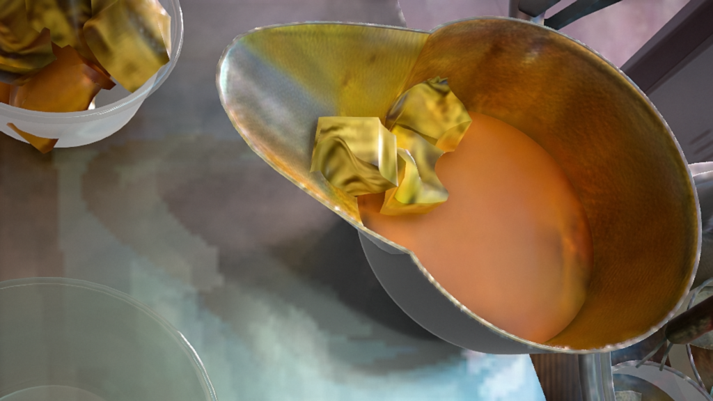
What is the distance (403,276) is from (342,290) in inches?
3.76

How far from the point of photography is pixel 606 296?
465 mm

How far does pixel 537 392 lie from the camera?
49.2cm

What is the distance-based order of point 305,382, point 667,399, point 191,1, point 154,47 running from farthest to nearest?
point 667,399
point 191,1
point 305,382
point 154,47

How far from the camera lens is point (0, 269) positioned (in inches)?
16.32

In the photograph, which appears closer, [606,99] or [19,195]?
[19,195]

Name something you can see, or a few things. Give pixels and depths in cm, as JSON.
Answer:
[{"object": "steel saucepan", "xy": [588, 173], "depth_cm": 50.8}]

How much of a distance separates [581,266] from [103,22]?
13.41 inches

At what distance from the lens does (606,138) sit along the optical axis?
1.610 feet

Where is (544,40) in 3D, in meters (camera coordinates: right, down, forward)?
(0.122, -0.104, 0.467)

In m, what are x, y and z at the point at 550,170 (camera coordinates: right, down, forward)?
(0.139, -0.021, 0.517)

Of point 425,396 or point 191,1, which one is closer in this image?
point 425,396

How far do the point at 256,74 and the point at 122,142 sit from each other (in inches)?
5.37

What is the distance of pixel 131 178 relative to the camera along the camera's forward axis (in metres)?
0.463

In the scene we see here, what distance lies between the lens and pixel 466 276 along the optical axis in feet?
1.503

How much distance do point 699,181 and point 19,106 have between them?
51.8 centimetres

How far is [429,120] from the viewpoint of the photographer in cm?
45.9

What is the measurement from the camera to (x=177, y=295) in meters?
0.441
